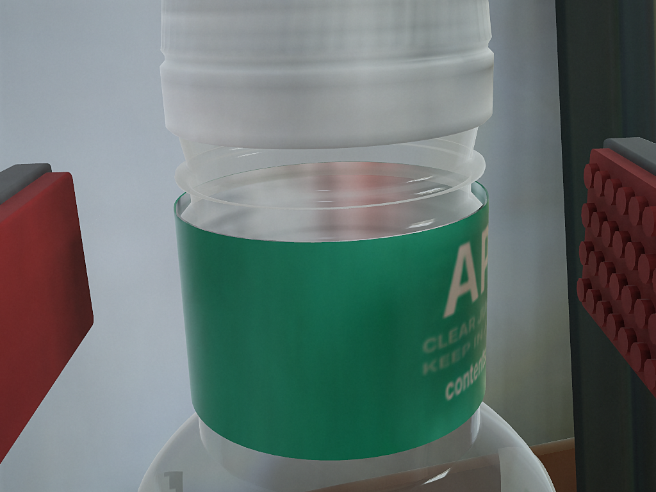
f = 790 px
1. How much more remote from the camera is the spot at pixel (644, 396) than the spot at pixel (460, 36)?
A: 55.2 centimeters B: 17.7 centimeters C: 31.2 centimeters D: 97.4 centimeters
B
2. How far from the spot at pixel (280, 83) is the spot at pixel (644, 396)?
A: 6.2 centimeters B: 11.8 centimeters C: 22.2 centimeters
C
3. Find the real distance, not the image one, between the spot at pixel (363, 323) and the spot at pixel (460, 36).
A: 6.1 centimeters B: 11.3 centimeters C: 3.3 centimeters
C
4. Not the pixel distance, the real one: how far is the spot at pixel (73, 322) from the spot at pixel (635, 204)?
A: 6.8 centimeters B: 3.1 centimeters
A
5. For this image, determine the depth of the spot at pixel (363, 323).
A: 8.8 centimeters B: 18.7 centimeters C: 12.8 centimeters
A
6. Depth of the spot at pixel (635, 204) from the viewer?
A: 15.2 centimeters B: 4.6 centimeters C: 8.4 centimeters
C
